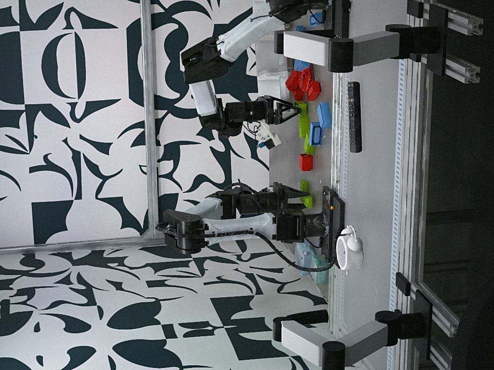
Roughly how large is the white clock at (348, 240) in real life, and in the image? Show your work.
True size ~ 11.1 cm
Edges: (347, 225), (351, 269)
Apparent size = sqrt((351 - 347)**2 + (269 - 225)**2) = 44 px
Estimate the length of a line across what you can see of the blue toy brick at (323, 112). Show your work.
True size ~ 7.1 cm
Edges: (322, 102), (326, 128)
Apparent size = sqrt((326 - 322)**2 + (128 - 102)**2) = 26 px
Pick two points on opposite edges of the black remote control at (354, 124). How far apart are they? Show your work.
True size ~ 17.1 cm
Edges: (353, 81), (356, 152)
Apparent size = sqrt((356 - 353)**2 + (152 - 81)**2) = 71 px
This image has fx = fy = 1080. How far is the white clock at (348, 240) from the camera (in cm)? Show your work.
Distance = focal length * true size / apparent size = 1080 * 11.1 / 44 = 272.5 cm
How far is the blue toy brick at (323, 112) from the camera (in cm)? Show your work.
Distance = focal length * true size / apparent size = 1080 * 7.1 / 26 = 294.9 cm
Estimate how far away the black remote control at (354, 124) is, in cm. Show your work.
Distance = focal length * true size / apparent size = 1080 * 17.1 / 71 = 260.1 cm
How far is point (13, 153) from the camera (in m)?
3.472
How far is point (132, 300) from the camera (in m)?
3.201
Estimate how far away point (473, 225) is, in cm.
387.3
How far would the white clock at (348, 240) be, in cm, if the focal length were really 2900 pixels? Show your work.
Distance = focal length * true size / apparent size = 2900 * 11.1 / 44 = 731.6 cm
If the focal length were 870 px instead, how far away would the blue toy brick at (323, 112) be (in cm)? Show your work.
Distance = focal length * true size / apparent size = 870 * 7.1 / 26 = 237.6 cm
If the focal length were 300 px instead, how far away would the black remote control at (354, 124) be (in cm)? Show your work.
Distance = focal length * true size / apparent size = 300 * 17.1 / 71 = 72.3 cm
